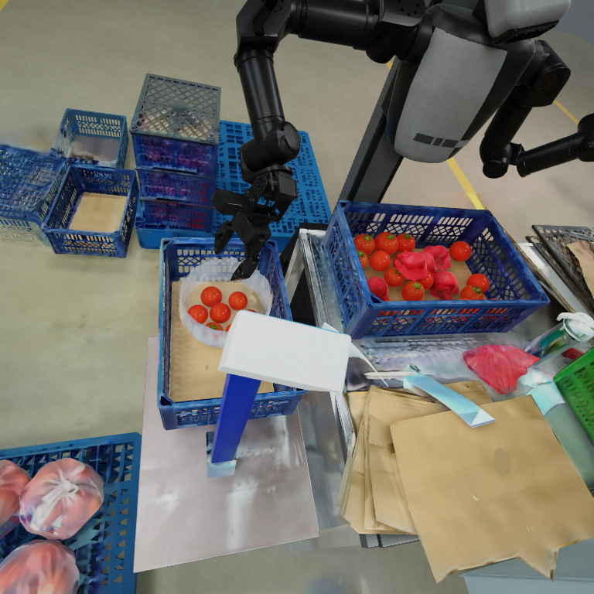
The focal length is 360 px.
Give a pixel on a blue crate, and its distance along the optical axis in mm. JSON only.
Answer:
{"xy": [169, 419], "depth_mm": 835}

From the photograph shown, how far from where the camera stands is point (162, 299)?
36.26 inches

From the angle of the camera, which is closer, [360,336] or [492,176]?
[360,336]

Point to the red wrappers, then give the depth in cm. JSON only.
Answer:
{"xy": [497, 371], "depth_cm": 92.5}

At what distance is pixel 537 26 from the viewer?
75.1 centimetres

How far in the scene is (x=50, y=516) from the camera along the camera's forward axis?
0.996 m

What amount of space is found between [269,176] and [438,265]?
62.3 cm

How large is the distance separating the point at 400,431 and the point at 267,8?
898mm

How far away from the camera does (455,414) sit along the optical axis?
0.805m

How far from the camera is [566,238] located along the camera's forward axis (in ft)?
4.559

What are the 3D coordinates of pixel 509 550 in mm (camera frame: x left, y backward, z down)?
(-393, -670, 469)

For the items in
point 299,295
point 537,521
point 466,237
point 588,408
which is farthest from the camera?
point 299,295

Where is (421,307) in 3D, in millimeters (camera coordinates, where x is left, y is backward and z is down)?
(-284, -830, 24)

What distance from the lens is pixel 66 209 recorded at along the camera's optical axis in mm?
1903

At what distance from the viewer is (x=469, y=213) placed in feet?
3.517

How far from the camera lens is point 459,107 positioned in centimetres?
92.9

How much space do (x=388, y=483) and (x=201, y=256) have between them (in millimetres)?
790

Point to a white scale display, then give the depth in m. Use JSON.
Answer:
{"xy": [312, 360], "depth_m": 0.371}

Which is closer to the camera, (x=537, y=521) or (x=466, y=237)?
(x=537, y=521)

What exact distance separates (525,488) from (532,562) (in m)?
0.132
